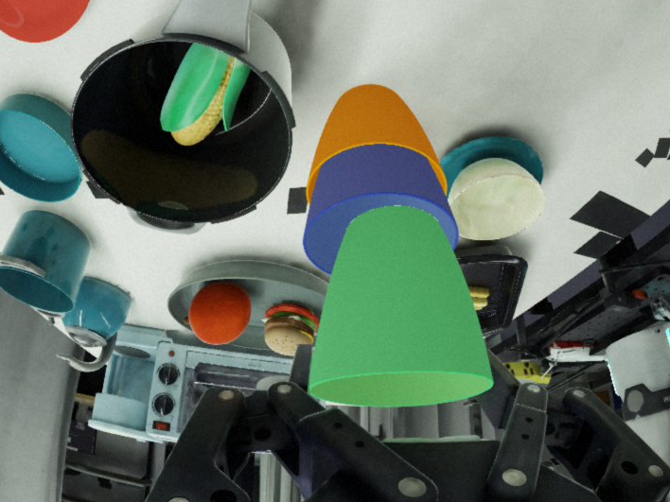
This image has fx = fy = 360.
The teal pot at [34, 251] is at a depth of 285 millimeters.
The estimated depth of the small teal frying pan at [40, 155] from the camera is 247 millimeters.
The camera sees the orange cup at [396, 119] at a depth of 182 millimeters.
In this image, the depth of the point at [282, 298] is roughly 479 millimeters.
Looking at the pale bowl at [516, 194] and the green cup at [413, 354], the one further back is the pale bowl.
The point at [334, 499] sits 67 millimeters from the camera.
